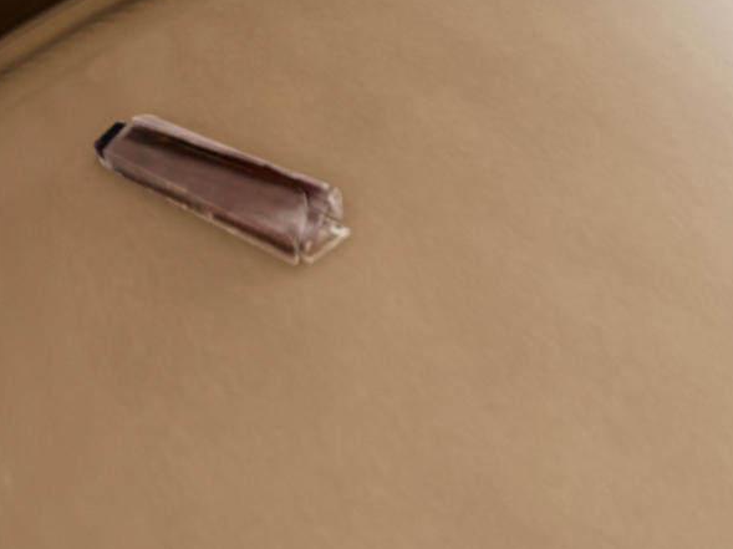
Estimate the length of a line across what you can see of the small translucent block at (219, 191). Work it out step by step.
True span ≈ 2.9 cm
Opposite edges: (205, 220), (240, 150)
Apparent span = sqrt((240 - 205)^2 + (220 - 150)^2) = 78 px
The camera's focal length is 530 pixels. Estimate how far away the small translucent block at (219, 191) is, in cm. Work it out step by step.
Depth = focal length * true span / apparent span = 530 * 2.9 / 78 = 19.7 cm
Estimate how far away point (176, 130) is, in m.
0.193
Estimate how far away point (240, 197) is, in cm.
17.9
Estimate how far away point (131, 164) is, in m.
0.184
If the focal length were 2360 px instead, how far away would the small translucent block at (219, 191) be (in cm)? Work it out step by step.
Depth = focal length * true span / apparent span = 2360 * 2.9 / 78 = 87.7 cm
